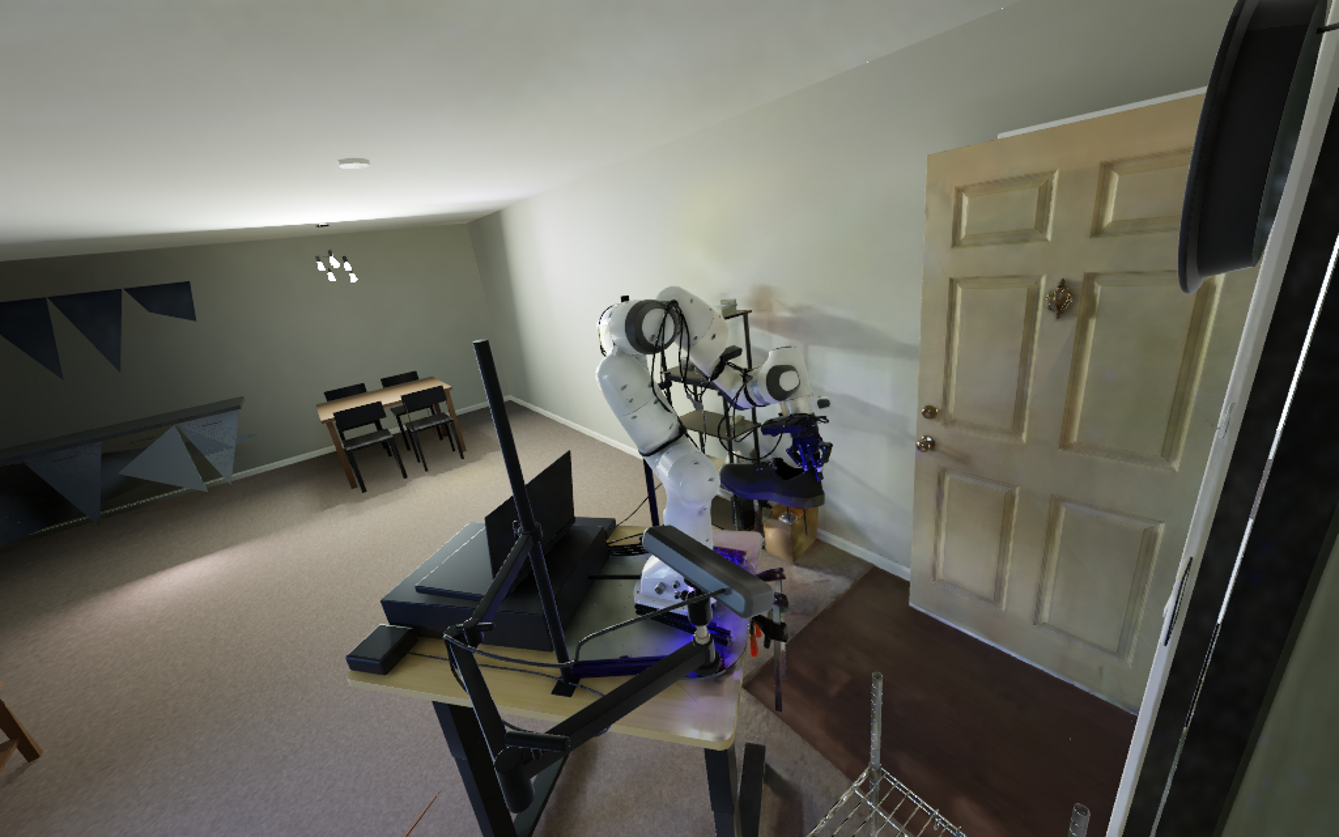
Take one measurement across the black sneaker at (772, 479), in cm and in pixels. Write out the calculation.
Actual span ≈ 24.2 cm
Opposite edges: (743, 463), (819, 506)
Apparent span = √((819 - 743)² + (506 - 463)²) = 87 px
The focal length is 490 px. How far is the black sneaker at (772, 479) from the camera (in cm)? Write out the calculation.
Distance = focal length × actual span / apparent span = 490 × 24.2 / 87 = 136.3 cm
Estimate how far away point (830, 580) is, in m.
2.737
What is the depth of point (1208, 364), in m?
1.375
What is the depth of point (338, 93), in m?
1.618
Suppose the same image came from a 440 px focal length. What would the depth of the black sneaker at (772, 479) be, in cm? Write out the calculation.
Distance = focal length × actual span / apparent span = 440 × 24.2 / 87 = 122.4 cm
